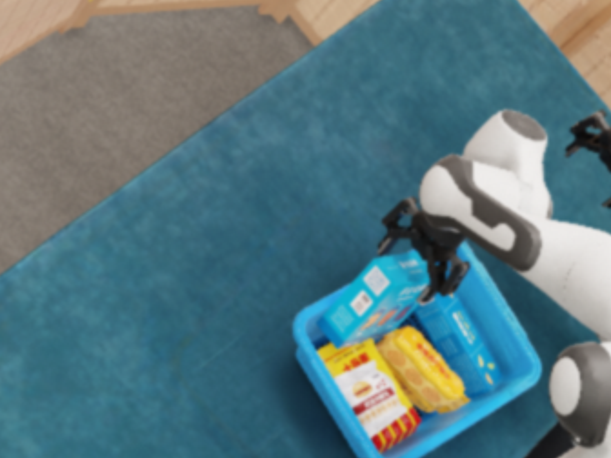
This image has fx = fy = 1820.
| viewer distance to the spot at pixel 219,328 | 2.68 m |
| d(the spot at pixel 219,328, the blue basket at pixel 528,368) | 0.48 m |
| the spot at pixel 393,346 ↔ the spot at pixel 462,455 distance | 0.21 m |
